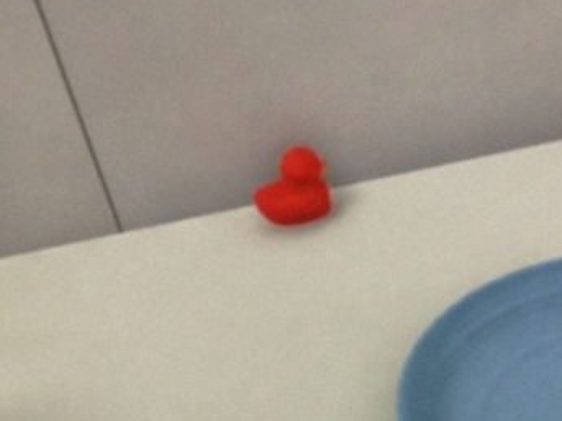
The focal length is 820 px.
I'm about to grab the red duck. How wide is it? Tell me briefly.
3.8 cm, roughly.
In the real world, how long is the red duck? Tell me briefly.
Somewhere around 5.4 cm.
